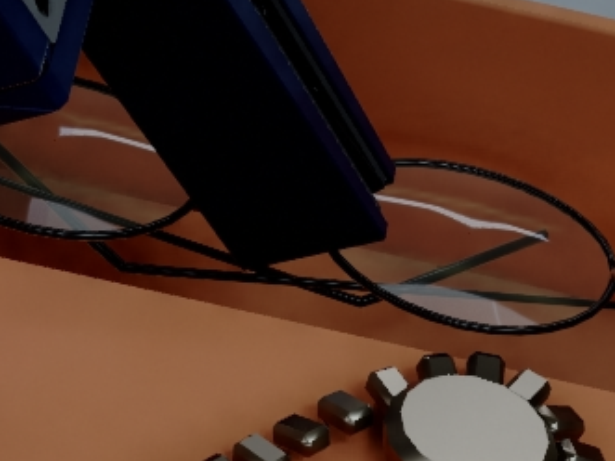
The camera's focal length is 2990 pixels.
How far does the camera sit from the grey metal bracelet @ 487,437? A rough figure will do. Say it as you would aloud. Forty-three centimetres.
Determine whether the point at 0,383 is positioned farther from the camera than the point at 389,17. No.
Roughly how far is the point at 426,114 from the grey metal bracelet @ 487,437 in the actual scene? A rough figure will do. Say it as you would aloud. Twelve centimetres.
